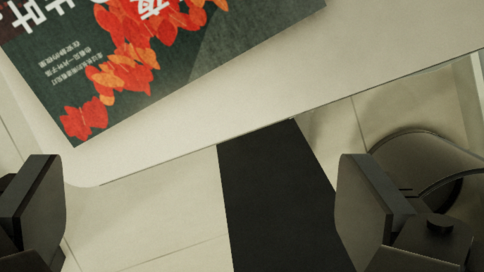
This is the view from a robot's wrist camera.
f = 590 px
[request] how much distance between gripper fingers and the spot at pixel column 220, row 127
Use inches. Return JSON.
[reply] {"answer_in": 6.2}
[request] What horizontal-and-vertical displacement aligns the gripper with the spot at pixel column 453, row 57 (inches)? Return JSON. Count right and down as positive.
[reply] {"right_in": 5.3, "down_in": 0.0}
[request] How far does the hand need to go straight ahead to be even with the spot at pixel column 453, row 57 (inches)? Return JSON.
[reply] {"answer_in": 6.0}
